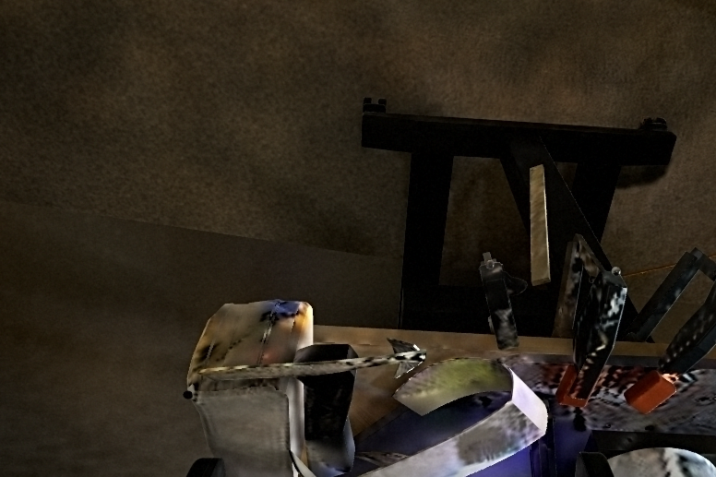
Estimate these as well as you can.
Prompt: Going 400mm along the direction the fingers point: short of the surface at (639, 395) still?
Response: no

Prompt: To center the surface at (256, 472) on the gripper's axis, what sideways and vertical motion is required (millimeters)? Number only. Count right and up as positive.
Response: -116, -193

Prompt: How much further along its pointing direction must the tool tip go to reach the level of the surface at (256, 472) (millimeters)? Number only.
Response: 201

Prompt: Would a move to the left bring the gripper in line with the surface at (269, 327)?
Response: yes

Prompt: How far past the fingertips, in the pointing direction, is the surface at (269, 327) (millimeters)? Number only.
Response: 228

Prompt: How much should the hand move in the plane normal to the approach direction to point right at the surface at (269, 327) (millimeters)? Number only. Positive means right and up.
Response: -105, -93

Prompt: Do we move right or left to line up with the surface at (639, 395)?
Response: right

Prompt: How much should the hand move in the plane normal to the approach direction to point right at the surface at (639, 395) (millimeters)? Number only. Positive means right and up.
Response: 179, -183

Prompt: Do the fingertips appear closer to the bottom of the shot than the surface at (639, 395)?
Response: yes

